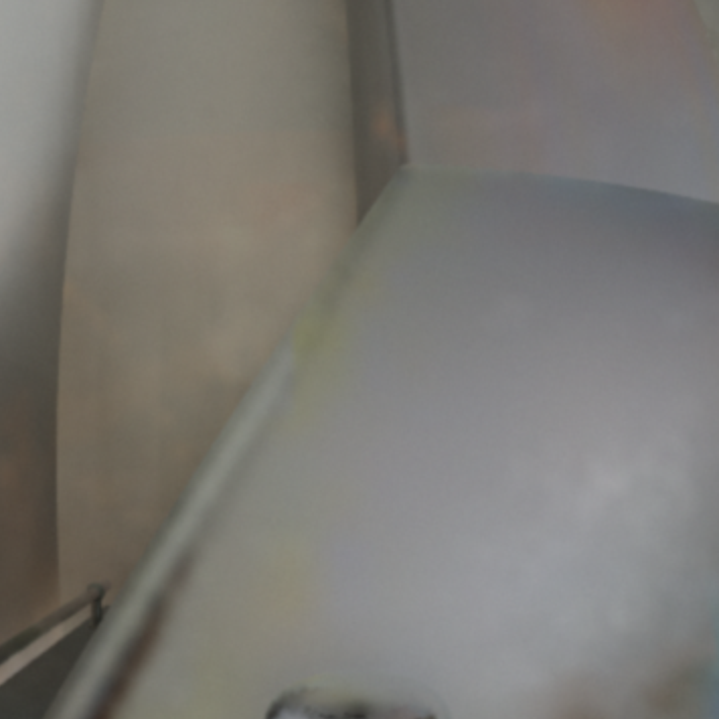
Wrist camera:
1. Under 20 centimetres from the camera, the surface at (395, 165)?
No.
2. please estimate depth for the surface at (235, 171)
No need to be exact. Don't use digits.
Fifty-eight centimetres.
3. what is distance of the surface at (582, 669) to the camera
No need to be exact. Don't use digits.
Eighteen centimetres.
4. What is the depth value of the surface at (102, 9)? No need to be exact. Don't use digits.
Sixty centimetres.
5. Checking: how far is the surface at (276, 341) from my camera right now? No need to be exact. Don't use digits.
Fifty-six centimetres.
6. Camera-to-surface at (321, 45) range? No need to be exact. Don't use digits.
Sixty-two centimetres.
